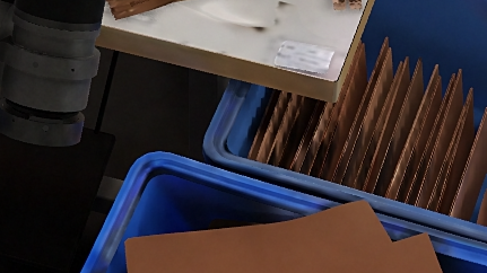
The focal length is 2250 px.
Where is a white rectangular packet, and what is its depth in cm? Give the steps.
Location: (296, 54)
Edges: (278, 51), (329, 61)
Span in pixels = sqrt((329 - 278)**2 + (61 - 51)**2) = 52 px
True span ~ 5.7 cm
Depth = focal length * true span / span in pixels = 2250 * 5.7 / 52 = 246.6 cm
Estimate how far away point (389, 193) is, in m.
2.53
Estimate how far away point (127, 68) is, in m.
3.43
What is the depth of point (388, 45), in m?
2.64
